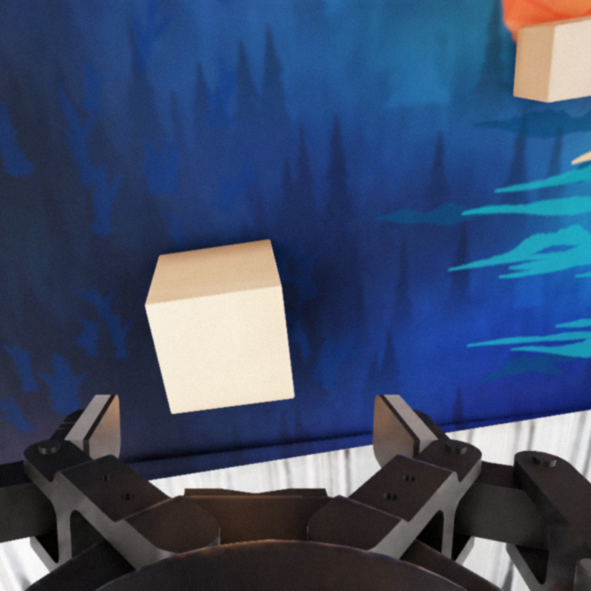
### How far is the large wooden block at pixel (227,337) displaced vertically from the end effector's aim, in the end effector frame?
1.3 centimetres up

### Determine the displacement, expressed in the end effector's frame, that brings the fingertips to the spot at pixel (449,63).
9.6 centimetres right, then 13.6 centimetres up, then 8.5 centimetres forward

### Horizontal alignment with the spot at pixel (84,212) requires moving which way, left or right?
left

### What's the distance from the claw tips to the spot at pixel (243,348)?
5.8 centimetres

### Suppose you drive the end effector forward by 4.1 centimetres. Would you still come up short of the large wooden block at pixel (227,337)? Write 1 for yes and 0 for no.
1

